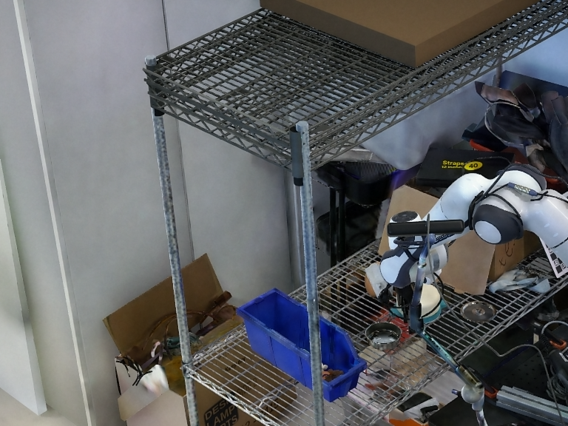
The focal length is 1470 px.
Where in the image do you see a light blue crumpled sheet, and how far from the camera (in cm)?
(521,276), 416.8 cm

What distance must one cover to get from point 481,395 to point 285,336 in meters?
0.766

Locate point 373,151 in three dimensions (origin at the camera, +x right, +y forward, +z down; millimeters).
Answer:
(280, 4599, -194)

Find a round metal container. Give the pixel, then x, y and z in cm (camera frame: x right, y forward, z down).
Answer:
[391, 332], at (29.3, 398.6, 32.5)

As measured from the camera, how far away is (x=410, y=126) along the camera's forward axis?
4423mm

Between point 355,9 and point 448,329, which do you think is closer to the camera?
point 355,9

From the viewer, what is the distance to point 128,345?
4601mm

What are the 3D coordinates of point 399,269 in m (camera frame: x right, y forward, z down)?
(0.286, 3.642, 0.141)

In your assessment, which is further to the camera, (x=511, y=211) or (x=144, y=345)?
(x=144, y=345)

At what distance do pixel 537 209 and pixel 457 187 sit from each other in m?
0.217

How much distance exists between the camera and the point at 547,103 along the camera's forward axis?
4224 mm

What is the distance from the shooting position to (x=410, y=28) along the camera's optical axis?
133.39 inches

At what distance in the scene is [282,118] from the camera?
10.460 ft

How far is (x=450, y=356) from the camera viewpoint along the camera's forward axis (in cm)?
340.3

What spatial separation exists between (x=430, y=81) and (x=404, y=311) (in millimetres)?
802

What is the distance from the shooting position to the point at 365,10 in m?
3.482

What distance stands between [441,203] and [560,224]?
1.062ft

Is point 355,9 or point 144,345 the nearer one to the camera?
point 355,9

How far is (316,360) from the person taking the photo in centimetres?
345.2
